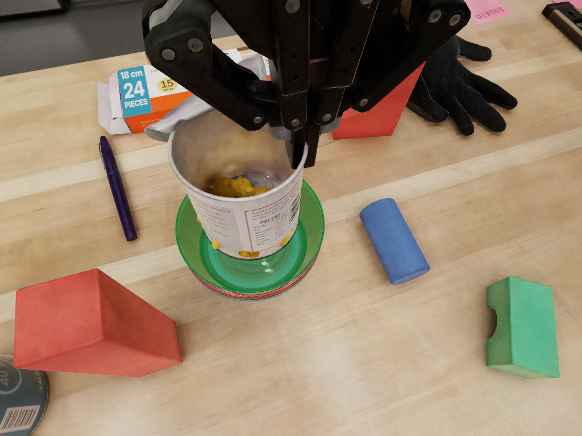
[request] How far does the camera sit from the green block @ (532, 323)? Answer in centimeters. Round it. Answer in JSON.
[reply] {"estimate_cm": 27}
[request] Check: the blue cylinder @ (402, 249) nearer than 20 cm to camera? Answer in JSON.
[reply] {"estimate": false}
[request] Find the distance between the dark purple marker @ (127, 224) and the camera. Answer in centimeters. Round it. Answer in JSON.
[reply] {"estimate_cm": 32}
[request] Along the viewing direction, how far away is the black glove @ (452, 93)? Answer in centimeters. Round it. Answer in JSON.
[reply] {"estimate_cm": 42}
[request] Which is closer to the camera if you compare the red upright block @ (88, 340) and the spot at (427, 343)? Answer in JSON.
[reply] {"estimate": "red upright block @ (88, 340)"}
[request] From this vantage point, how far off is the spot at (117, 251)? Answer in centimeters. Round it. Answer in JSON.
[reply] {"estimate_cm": 32}
